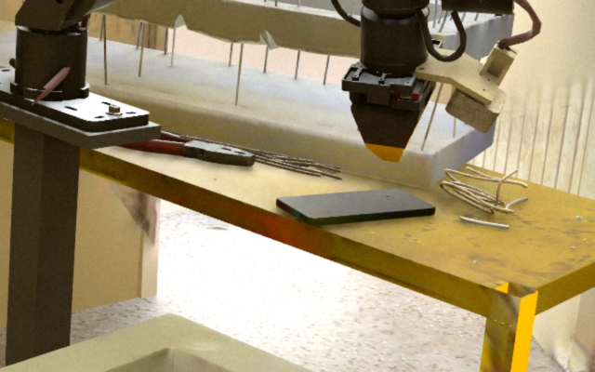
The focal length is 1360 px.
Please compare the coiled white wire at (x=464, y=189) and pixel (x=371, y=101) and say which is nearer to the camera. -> pixel (x=371, y=101)
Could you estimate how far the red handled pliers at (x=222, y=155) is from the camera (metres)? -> 1.42
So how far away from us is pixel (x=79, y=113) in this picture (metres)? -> 1.15
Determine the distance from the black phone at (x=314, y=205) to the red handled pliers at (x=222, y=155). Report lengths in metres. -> 0.17
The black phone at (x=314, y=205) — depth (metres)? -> 1.28
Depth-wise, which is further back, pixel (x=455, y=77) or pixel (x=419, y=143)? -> pixel (x=419, y=143)
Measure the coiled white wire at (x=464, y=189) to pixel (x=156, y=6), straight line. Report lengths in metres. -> 0.41
